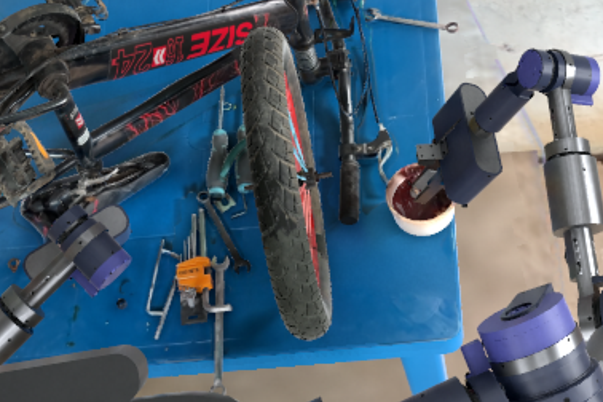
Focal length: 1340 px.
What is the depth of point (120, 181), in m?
2.119
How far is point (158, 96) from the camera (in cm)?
205.9
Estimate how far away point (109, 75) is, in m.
1.934
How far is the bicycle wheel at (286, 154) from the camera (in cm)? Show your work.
Physical size ≈ 40.4 cm
Opposite edges: (282, 33), (293, 334)
Size in the image = √((293 - 282)² + (334 - 33)²) = 301 px
Depth = focal length · physical size / size in the image = 1340 · 40.4 / 301 = 179.9 cm
